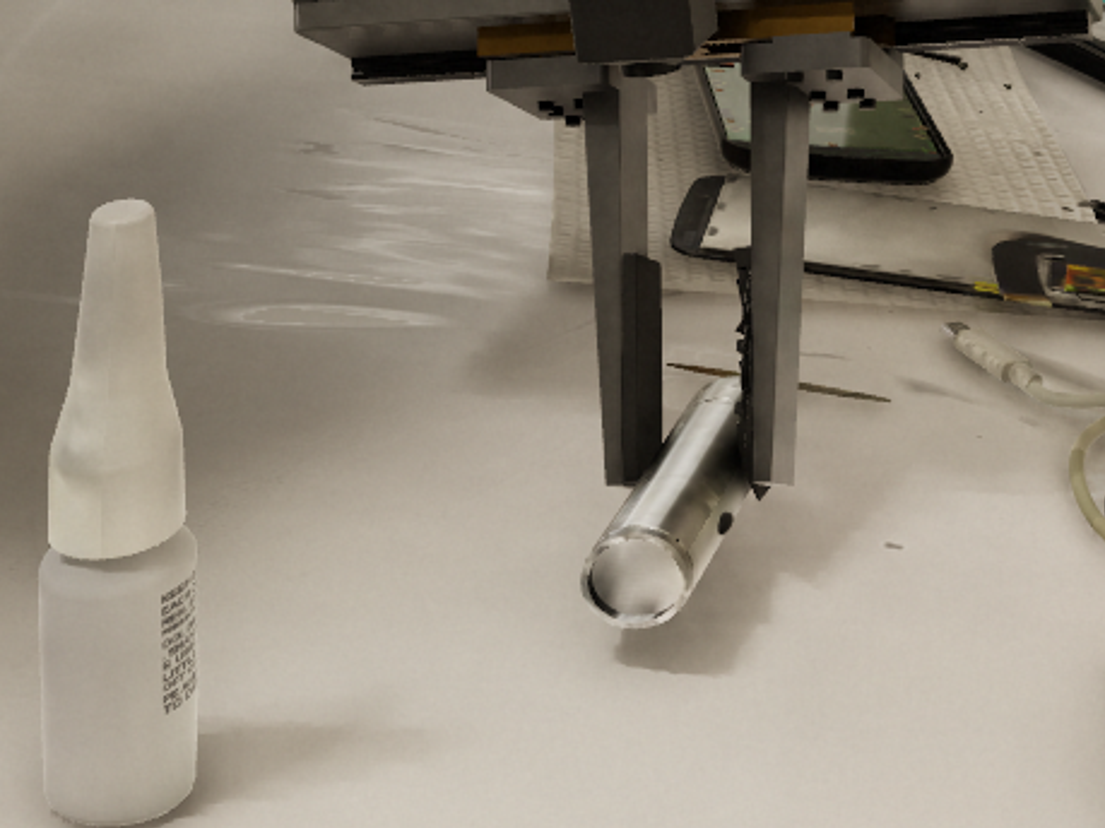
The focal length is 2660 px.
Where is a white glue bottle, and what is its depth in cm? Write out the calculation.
Pixel: (104, 684)
Endpoints: (41, 675), (196, 675)
Span in pixels = 196 - 41 = 155 px
True span ≈ 2.6 cm
Distance from the camera = focal length * true span / span in pixels = 2660 * 2.6 / 155 = 44.6 cm
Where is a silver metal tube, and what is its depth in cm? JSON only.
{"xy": [670, 557], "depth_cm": 51.0}
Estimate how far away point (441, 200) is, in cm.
75.1
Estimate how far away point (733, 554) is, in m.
0.571
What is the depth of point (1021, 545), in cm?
59.0
